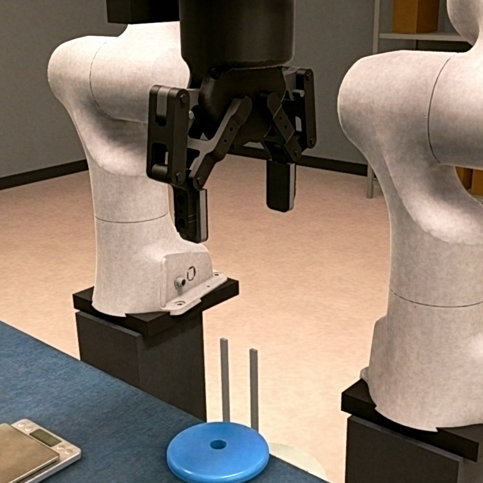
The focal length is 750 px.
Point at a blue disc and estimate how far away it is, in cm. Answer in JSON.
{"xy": [195, 447], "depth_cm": 79.1}
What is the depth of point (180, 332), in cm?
116.0
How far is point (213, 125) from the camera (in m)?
0.486
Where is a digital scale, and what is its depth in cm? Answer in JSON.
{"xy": [41, 451], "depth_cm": 78.1}
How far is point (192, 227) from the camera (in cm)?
49.7
